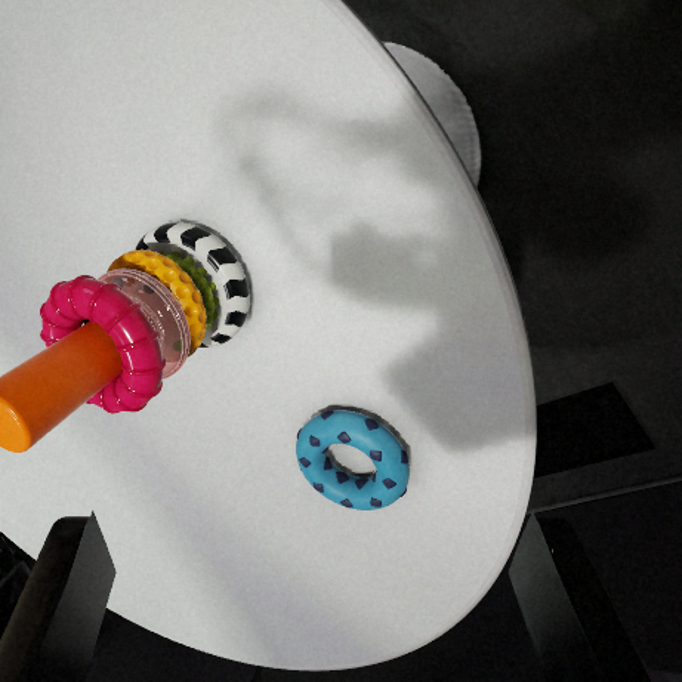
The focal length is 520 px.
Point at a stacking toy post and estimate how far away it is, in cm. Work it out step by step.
Position in the image: (73, 382)
Edges: (30, 358), (67, 416)
Size in the image = sqrt((67 - 30)^2 + (416 - 358)^2) = 69 px
True size: about 3.9 cm
Depth = focal length * true size / size in the image = 520 * 3.9 / 69 = 29.4 cm
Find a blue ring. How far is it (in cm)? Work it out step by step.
Position in the image: (355, 429)
Edges: (311, 418), (394, 502)
Size in the image = sqrt((394 - 311)^2 + (502 - 418)^2) = 118 px
True size: about 9.4 cm
Depth = focal length * true size / size in the image = 520 * 9.4 / 118 = 41.4 cm
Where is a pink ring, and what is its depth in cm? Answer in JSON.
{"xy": [144, 354], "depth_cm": 31.0}
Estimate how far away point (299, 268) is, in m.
0.380
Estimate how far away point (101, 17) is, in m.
0.350
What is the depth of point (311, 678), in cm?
171.0
